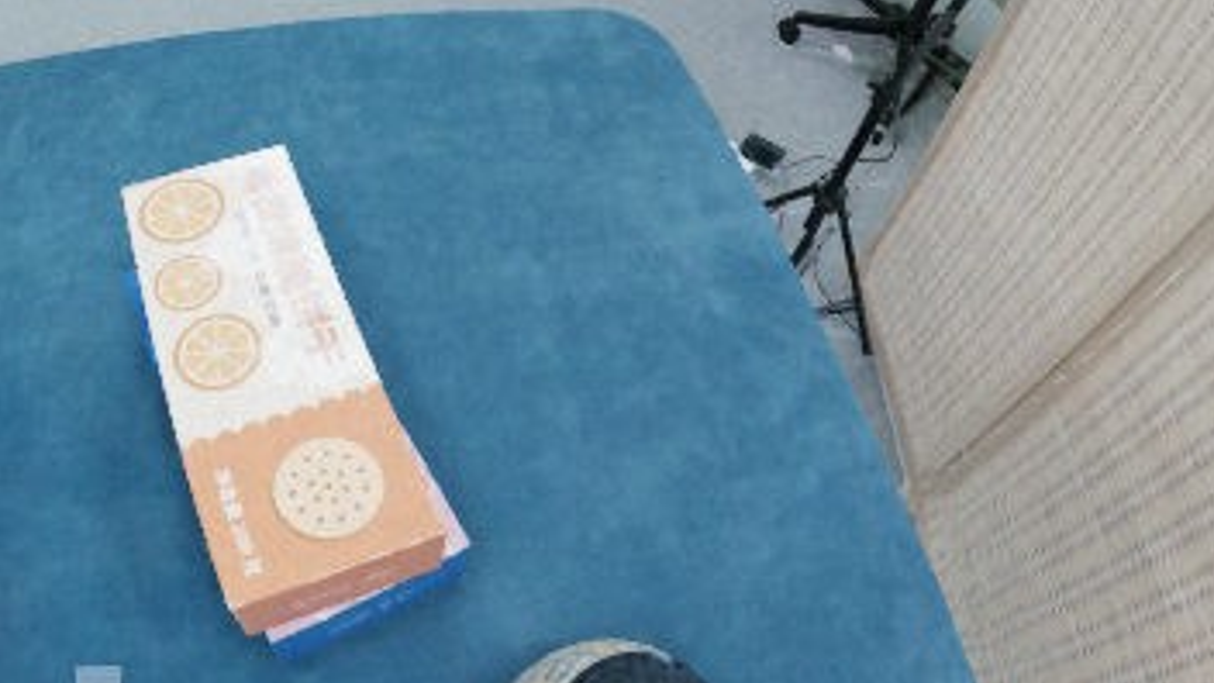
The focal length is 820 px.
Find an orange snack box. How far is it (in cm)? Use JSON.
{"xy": [305, 536], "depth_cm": 29.4}
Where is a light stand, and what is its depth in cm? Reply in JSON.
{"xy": [829, 198], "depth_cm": 128.1}
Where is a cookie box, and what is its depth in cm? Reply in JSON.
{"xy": [381, 605], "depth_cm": 34.4}
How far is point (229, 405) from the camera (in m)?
0.320
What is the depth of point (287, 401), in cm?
32.5
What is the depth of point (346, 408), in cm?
32.7
